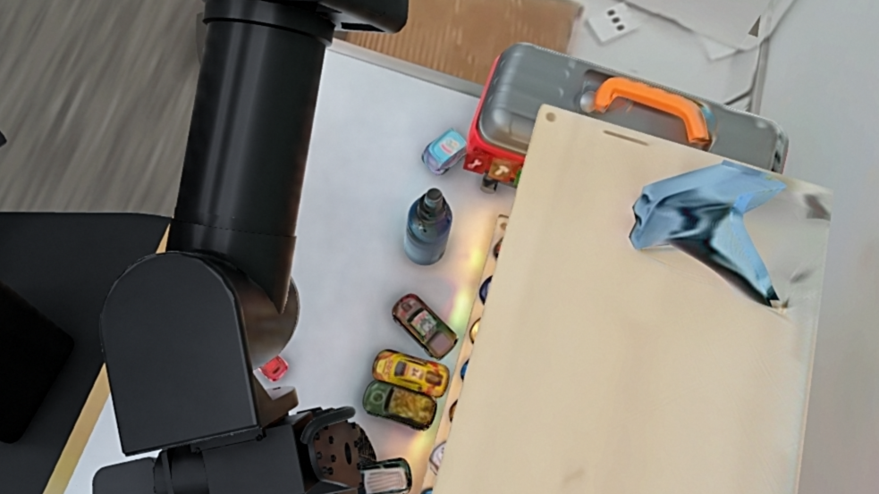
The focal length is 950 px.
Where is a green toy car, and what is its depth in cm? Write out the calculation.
Position in the image: (398, 400)
Opposite edges: (364, 393), (435, 416)
Span in pixels = sqrt((435 - 364)**2 + (416 - 393)**2) = 75 px
True span ~ 6.6 cm
Distance from the camera = focal length * true span / span in pixels = 950 * 6.6 / 75 = 83.6 cm
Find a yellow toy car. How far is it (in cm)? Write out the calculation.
Position in the image: (411, 368)
Opposite edges: (373, 360), (447, 384)
Span in pixels = sqrt((447 - 373)**2 + (384 - 360)**2) = 78 px
True span ~ 6.9 cm
Distance from the camera = focal length * true span / span in pixels = 950 * 6.9 / 78 = 84.0 cm
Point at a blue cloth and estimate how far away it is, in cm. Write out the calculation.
Position in the image: (704, 211)
Opposite edges: (702, 263), (737, 163)
Span in pixels = sqrt((737 - 702)**2 + (263 - 163)**2) = 106 px
True span ~ 7.5 cm
Distance from the camera = focal length * true span / span in pixels = 950 * 7.5 / 106 = 67.2 cm
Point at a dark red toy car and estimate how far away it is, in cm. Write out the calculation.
Position in the image: (426, 336)
Opposite edges: (398, 300), (449, 351)
Span in pixels = sqrt((449 - 398)**2 + (351 - 300)**2) = 72 px
True span ~ 6.6 cm
Distance from the camera = focal length * true span / span in pixels = 950 * 6.6 / 72 = 87.1 cm
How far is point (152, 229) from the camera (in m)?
1.336
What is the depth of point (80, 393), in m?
1.239
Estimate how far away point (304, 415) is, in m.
0.566
